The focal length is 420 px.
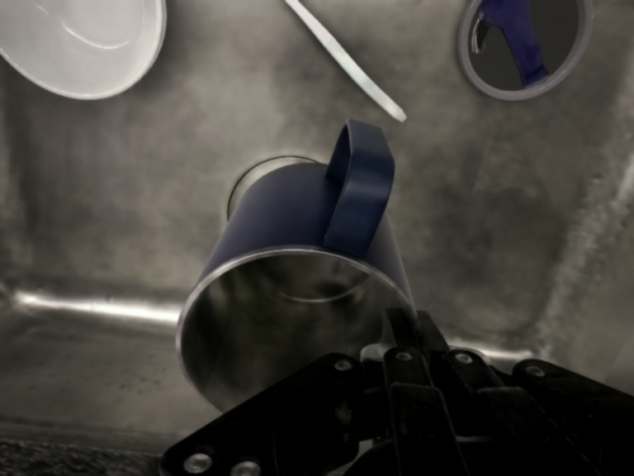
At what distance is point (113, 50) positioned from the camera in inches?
12.38

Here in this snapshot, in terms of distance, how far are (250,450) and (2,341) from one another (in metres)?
0.389

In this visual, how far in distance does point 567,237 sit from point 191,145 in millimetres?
336

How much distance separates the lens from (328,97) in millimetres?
333

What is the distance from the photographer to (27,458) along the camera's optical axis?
0.997 feet

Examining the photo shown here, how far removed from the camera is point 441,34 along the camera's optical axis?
1.019 ft

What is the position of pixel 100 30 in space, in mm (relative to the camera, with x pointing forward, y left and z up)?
(311, 159, 151)

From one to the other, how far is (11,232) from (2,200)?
0.103 ft

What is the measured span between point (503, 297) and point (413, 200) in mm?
135

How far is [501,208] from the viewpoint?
0.368 metres

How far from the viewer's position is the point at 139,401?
1.113 feet

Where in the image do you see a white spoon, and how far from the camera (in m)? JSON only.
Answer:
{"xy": [347, 64], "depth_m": 0.316}

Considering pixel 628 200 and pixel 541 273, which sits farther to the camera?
pixel 541 273

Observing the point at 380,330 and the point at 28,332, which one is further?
the point at 28,332

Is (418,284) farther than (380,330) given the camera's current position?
Yes

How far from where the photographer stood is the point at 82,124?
0.345m

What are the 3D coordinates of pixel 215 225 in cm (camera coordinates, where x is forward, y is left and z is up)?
(38.5, 9.2, 1.2)

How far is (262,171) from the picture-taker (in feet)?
1.195
